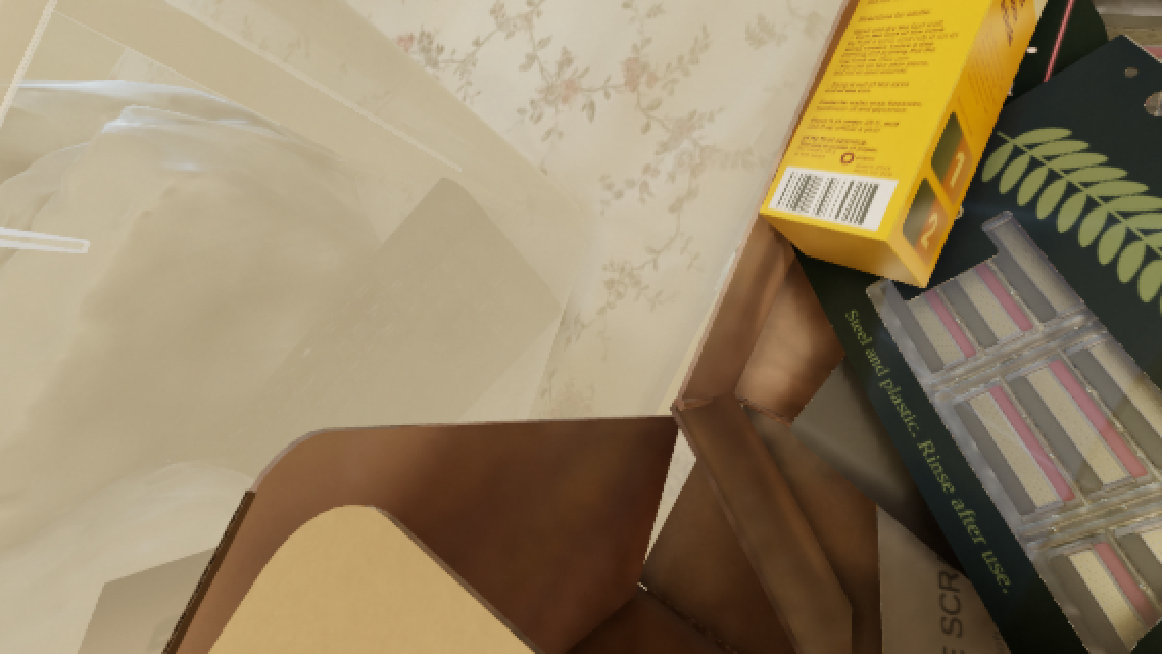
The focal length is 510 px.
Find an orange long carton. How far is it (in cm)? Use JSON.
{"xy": [950, 62], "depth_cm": 16.1}
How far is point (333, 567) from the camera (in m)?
0.072
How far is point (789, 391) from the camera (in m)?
0.264
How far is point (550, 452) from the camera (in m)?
0.160
